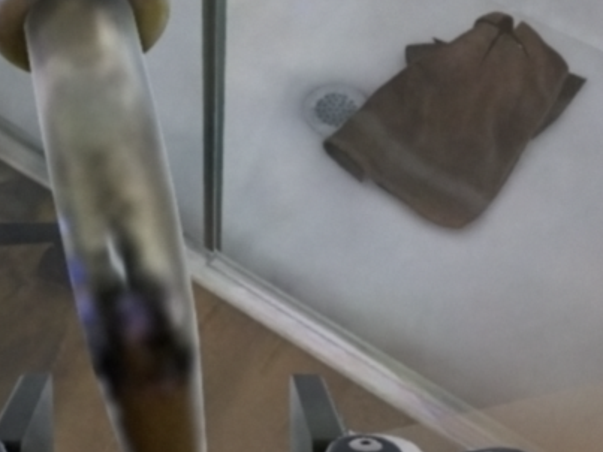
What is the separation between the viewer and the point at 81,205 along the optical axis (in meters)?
0.137

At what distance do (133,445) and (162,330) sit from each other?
0.045 meters

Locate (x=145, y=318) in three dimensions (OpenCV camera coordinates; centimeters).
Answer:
(-2.4, 1.4, 14.2)

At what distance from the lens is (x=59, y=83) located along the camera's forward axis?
0.461ft

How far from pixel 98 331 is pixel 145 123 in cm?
3.3

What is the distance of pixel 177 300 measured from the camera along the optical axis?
0.145 metres

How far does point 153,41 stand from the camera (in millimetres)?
166

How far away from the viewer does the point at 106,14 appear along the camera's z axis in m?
0.148

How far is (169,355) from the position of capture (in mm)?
149

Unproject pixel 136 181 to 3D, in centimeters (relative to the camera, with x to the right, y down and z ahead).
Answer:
(-2.4, -0.7, 13.8)

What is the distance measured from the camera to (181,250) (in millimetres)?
145

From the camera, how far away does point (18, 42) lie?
0.156 m

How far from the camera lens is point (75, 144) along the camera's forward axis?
5.39 inches

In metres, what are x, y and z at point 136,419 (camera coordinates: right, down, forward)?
(-0.029, 0.034, 0.164)
